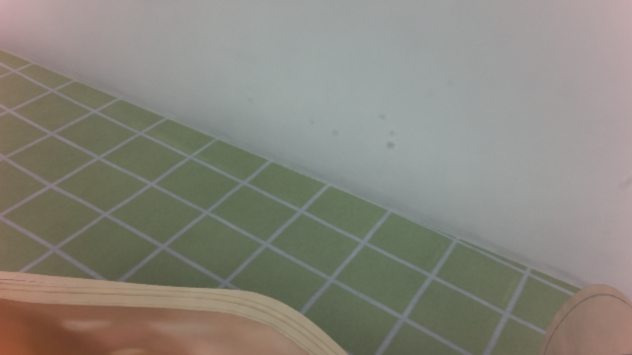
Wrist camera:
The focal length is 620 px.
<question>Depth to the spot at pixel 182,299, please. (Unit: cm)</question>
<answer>18cm.</answer>
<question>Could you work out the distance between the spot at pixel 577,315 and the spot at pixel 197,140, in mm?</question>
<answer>391mm.</answer>
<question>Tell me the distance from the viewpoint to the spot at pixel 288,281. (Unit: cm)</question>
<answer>36cm.</answer>
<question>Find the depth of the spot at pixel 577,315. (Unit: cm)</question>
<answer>10cm.</answer>
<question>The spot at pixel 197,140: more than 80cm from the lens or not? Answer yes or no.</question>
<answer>No.</answer>
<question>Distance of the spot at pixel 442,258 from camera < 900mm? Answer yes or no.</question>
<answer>Yes.</answer>
